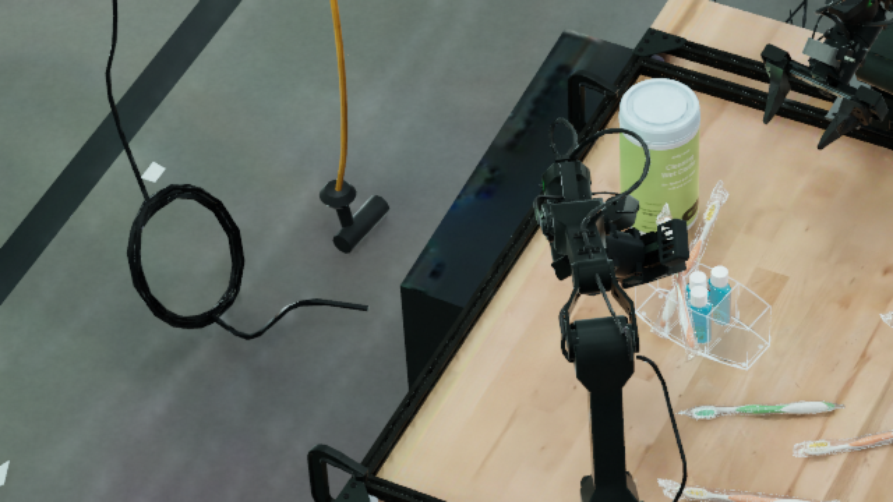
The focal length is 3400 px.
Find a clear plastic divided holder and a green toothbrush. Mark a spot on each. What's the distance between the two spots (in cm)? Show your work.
Clear plastic divided holder: pixel (743, 329), depth: about 439.9 cm
Green toothbrush: pixel (699, 410), depth: about 438.3 cm
Gap across the image: about 11.9 cm
Depth gap = 439.9 - 438.3 = 1.6 cm
Distance = sqrt(gap across the image^2 + depth gap^2) = sqrt(11.9^2 + 1.6^2) = 12.0 cm
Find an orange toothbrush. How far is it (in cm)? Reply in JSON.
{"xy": [713, 208], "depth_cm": 445.3}
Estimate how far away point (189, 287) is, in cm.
577.2
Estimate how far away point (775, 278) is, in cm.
456.8
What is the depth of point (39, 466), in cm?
550.7
